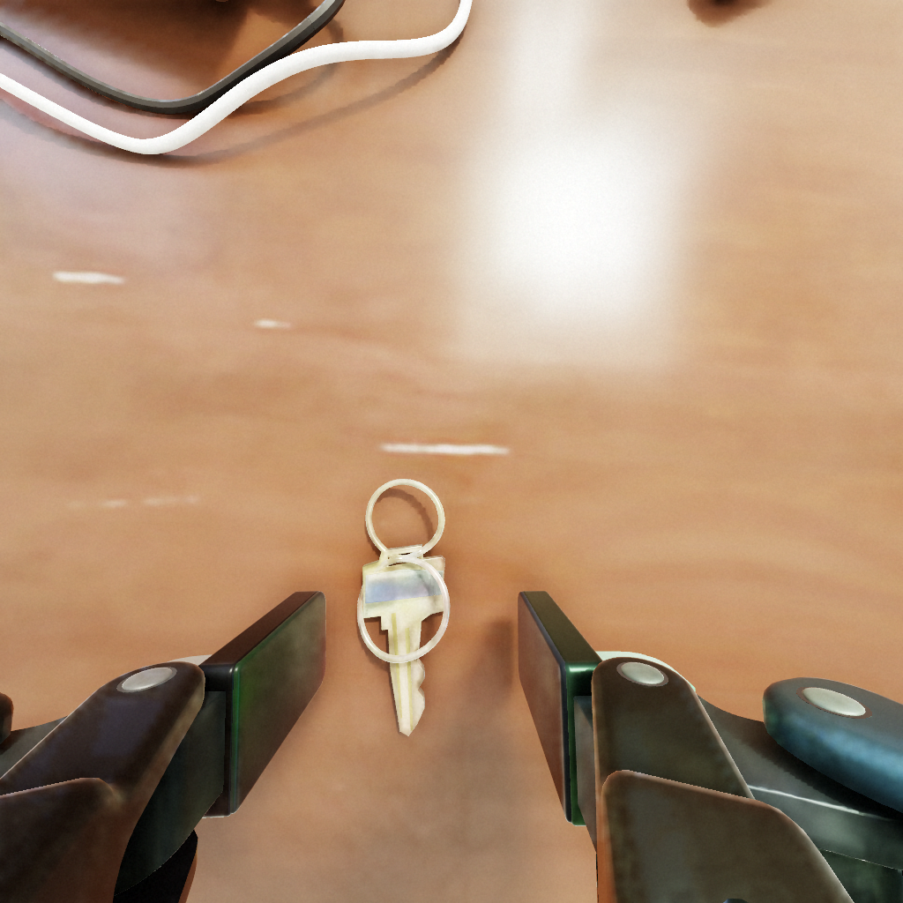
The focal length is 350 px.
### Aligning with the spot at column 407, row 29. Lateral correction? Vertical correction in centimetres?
Left 0.7 cm, up 18.5 cm.

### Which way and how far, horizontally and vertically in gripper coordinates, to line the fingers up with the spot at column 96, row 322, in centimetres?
Left 9.9 cm, up 8.6 cm.

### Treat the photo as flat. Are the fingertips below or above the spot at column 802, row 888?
Above.

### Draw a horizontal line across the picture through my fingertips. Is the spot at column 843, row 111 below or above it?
Above.

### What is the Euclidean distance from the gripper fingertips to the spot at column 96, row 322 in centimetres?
13.2 cm.

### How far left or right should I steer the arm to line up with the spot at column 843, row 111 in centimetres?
Right 13.5 cm.

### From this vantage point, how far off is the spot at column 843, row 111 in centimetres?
11.4 cm.

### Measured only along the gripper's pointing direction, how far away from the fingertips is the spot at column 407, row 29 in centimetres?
0.8 cm.

